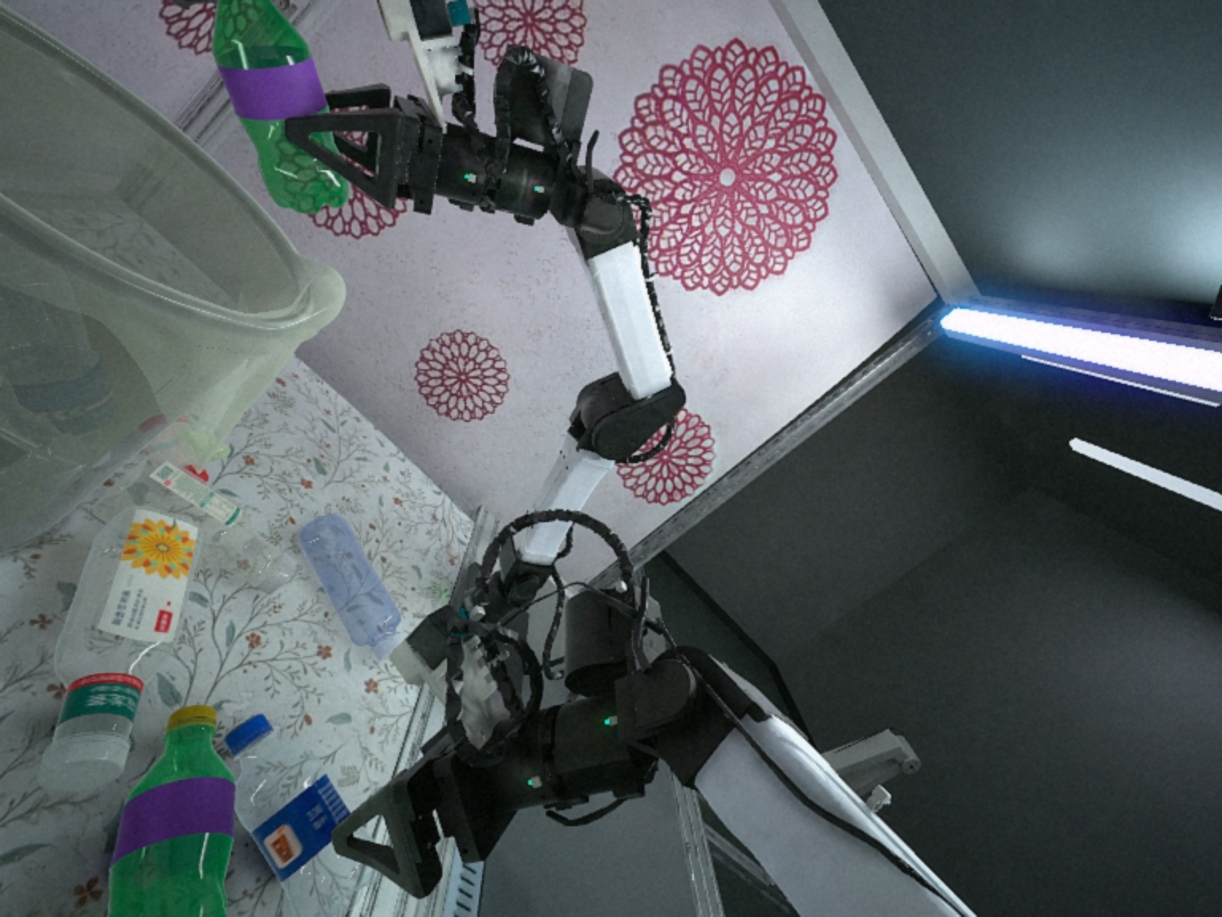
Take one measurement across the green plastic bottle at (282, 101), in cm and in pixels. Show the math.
Actual size ≈ 6.2 cm
Edge pixels: (238, 119), (322, 87)
Size in the image = √((322 − 238)² + (119 − 87)²) = 90 px
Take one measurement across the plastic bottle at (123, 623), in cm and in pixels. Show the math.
Actual size ≈ 17.6 cm
Edge pixels: (83, 735), (164, 511)
Size in the image = √((164 − 83)² + (735 − 511)²) = 238 px
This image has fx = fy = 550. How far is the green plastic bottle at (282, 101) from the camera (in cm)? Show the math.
Distance from the camera = focal length × actual size / size in the image = 550 × 6.2 / 90 = 37.9 cm
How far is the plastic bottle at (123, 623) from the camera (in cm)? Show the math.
Distance from the camera = focal length × actual size / size in the image = 550 × 17.6 / 238 = 40.7 cm
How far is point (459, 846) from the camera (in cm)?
33.5
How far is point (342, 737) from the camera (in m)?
0.531
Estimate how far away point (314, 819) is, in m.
0.407
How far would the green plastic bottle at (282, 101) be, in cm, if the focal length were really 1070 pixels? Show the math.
Distance from the camera = focal length × actual size / size in the image = 1070 × 6.2 / 90 = 73.7 cm
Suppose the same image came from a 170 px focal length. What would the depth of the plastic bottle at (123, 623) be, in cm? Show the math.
Distance from the camera = focal length × actual size / size in the image = 170 × 17.6 / 238 = 12.6 cm
